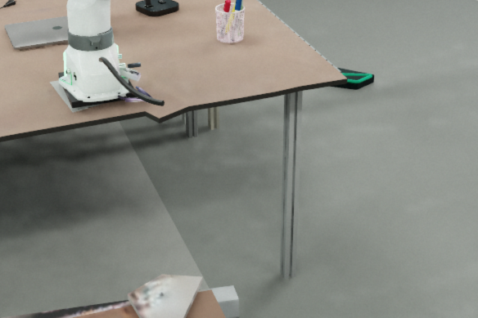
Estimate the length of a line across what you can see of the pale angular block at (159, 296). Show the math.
Actual size ≈ 12.0 cm
Edge pixels: (127, 296), (195, 296)
Size in pixels = 195 - 127 = 68 px
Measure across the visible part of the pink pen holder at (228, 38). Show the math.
Actual size ≈ 8.2 cm
Edge pixels: (216, 22), (243, 23)
Size in pixels = √((243 - 216)² + (23 - 22)²) = 27 px
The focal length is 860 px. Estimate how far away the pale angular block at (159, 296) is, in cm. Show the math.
Depth = focal length · actual size / size in pixels = 860 · 12.0 / 68 = 151.8 cm
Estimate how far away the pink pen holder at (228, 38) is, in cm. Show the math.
Depth = focal length · actual size / size in pixels = 860 · 8.2 / 27 = 261.2 cm
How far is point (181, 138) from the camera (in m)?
3.606
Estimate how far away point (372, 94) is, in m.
3.907
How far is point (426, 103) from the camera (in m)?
3.802
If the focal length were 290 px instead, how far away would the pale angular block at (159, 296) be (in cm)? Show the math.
Depth = focal length · actual size / size in pixels = 290 · 12.0 / 68 = 51.2 cm
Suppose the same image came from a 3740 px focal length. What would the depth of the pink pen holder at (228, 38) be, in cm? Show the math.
Depth = focal length · actual size / size in pixels = 3740 · 8.2 / 27 = 1135.9 cm
